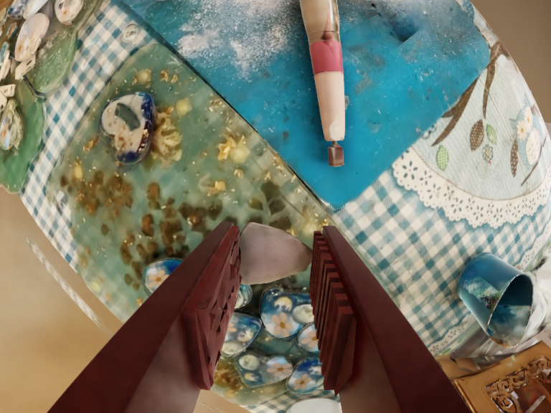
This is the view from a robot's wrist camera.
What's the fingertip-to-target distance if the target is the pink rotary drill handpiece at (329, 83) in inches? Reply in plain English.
I estimate 4.3 in.
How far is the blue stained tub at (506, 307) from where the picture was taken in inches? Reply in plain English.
I'd say 6.2 in.
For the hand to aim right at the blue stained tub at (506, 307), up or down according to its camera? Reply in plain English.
The gripper should go down.
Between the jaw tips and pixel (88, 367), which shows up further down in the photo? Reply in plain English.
Pixel (88, 367) is further down in the photo.
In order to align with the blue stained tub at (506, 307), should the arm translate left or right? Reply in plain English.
That's right.
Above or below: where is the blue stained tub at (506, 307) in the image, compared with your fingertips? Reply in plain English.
The blue stained tub at (506, 307) appears below the fingertips in the image.
